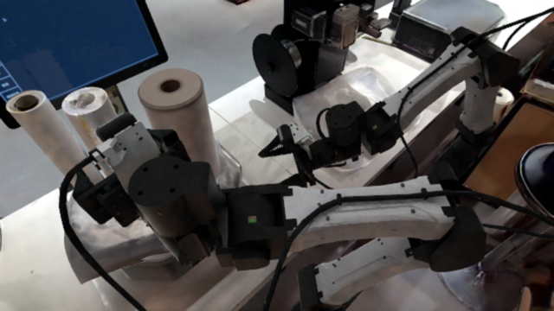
The surface at [254, 217] and the thin white roll at [39, 119]: which one is nearer to the camera?
Options: the surface at [254, 217] | the thin white roll at [39, 119]
-> the surface at [254, 217]
Does the surface at [89, 48] or the surface at [509, 221] sit farther from the camera?
Options: the surface at [509, 221] | the surface at [89, 48]
-> the surface at [509, 221]
how far away is the thin white roll at [39, 119] from the surface at [325, 22]
Options: 43.0 cm | 64.1 cm
-> 64.1 cm
delta depth the surface at [157, 276] vs the surface at [22, 93]?
Options: 31.7 cm | 22.4 cm
-> 22.4 cm
Tell me the distance between the camera and the surface at [325, 22].
Options: 149.1 cm | 80.8 cm
-> 80.8 cm
Find the real distance, not the image one, between the surface at [254, 217] and the surface at [157, 276].
Options: 49.3 cm | 35.0 cm | 69.4 cm
-> 49.3 cm
depth of the surface at [163, 150]
Options: 73.6 cm | 46.2 cm | 28.9 cm
-> 46.2 cm
